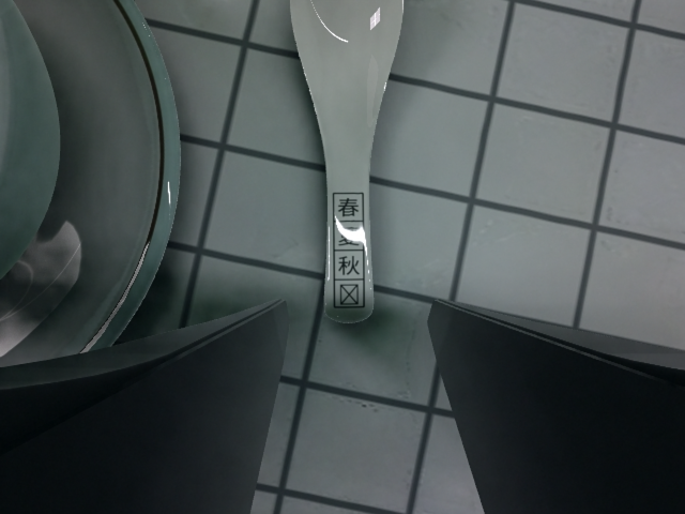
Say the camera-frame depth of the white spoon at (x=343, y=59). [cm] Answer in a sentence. The distance from the camera to the white spoon at (x=343, y=59) is 11.5 centimeters.
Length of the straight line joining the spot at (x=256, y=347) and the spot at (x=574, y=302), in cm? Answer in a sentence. The spot at (x=256, y=347) and the spot at (x=574, y=302) are 11.6 centimeters apart.
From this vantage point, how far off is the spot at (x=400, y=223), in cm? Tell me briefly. The depth of the spot at (x=400, y=223) is 11.8 centimeters.
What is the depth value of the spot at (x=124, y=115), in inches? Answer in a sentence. Measured from the camera, the spot at (x=124, y=115) is 4.2 inches away.
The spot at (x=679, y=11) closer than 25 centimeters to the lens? yes
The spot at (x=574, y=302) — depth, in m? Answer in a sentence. Relative to the camera, the spot at (x=574, y=302) sits at a depth of 0.118 meters.
